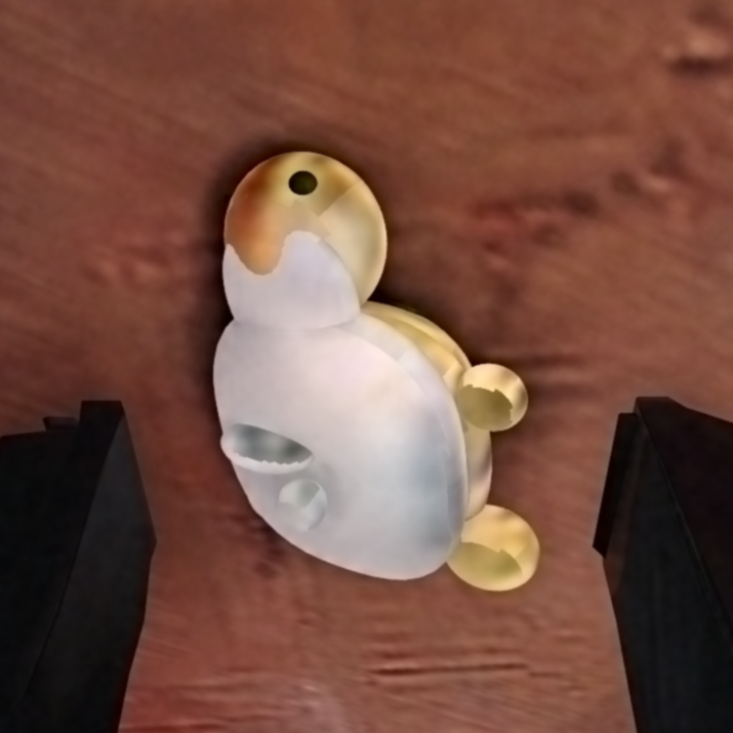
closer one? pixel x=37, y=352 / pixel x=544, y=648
pixel x=37, y=352
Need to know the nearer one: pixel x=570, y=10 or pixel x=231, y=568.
pixel x=570, y=10
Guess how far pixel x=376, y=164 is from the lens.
3.4 inches
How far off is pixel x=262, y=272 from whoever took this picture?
3.1 inches
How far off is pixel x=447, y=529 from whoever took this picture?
3.4 inches
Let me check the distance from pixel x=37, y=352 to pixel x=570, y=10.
2.9 inches
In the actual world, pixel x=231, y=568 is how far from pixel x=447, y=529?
2.3 inches
